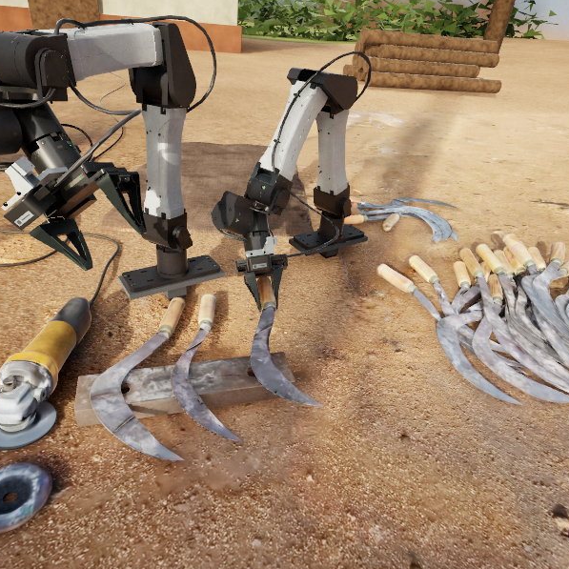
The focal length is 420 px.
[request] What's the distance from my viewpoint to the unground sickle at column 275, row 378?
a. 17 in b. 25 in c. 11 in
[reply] b
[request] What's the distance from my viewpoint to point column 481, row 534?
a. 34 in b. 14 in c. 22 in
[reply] c
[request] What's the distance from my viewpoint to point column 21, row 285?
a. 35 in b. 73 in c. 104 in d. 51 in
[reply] a
